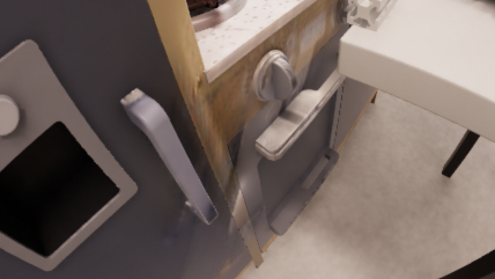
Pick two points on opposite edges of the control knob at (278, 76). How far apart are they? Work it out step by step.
Real size ≈ 3.6 cm
Opposite edges: (259, 76), (295, 76)
Apparent size = 295 - 259 = 36 px
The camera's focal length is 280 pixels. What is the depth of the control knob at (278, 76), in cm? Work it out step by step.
Depth = focal length × real size / apparent size = 280 × 3.6 / 36 = 28.0 cm
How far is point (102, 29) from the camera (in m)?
0.14
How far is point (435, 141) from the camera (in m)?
0.77
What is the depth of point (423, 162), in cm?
73.1
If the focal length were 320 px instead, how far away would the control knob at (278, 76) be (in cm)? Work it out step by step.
Depth = focal length × real size / apparent size = 320 × 3.6 / 36 = 32.0 cm
